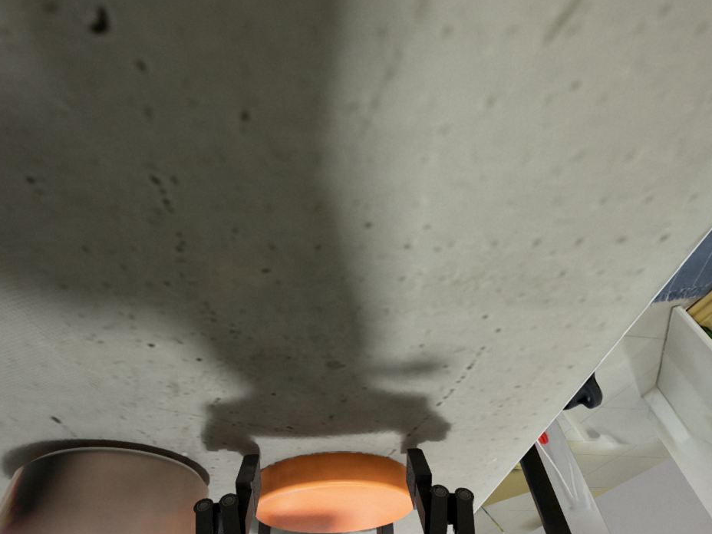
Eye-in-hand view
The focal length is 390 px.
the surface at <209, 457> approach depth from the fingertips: 0.9 cm
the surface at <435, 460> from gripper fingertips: 5.9 cm
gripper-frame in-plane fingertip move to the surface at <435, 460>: 5.5 cm to the right; 1.2 cm down
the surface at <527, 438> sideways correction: 9.6 cm to the right
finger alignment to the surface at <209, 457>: 6.1 cm to the left; 0.1 cm up
